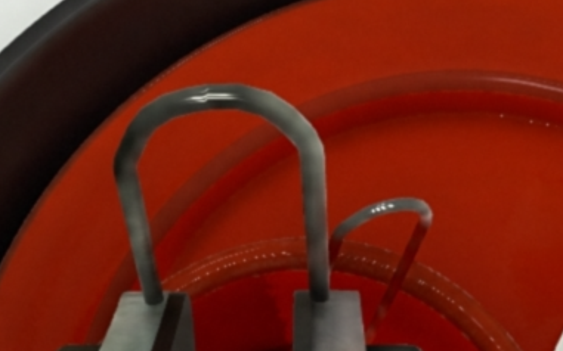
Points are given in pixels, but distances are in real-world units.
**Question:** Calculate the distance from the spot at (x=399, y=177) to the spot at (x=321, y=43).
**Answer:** Between the spot at (x=399, y=177) and the spot at (x=321, y=43), the distance is 0.044 m.

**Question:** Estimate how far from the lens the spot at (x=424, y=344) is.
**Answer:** The range from the camera to the spot at (x=424, y=344) is 0.203 m.

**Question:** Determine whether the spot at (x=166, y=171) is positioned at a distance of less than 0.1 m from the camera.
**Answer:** Nope.

